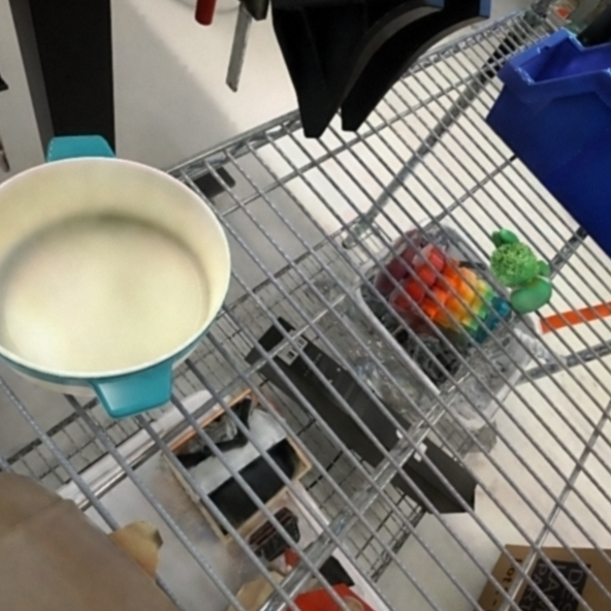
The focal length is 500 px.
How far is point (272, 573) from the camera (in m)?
0.561
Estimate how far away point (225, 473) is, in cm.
59.7
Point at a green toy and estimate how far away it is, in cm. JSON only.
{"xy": [506, 263], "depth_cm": 43.0}
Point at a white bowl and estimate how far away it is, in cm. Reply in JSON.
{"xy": [124, 264], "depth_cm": 31.5}
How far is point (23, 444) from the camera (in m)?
0.823
